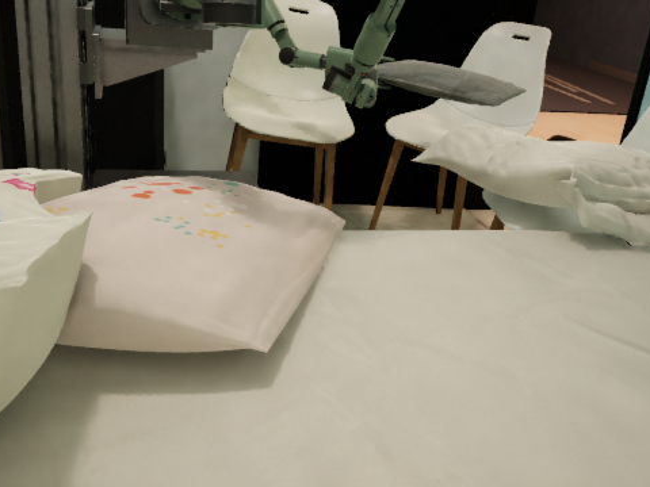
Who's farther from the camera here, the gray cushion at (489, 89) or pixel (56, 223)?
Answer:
gray cushion at (489, 89)
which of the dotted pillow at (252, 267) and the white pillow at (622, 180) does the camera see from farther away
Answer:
white pillow
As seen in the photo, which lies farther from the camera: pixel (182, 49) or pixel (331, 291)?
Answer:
pixel (182, 49)
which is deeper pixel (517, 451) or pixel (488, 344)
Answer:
pixel (488, 344)
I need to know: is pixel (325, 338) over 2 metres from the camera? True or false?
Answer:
false
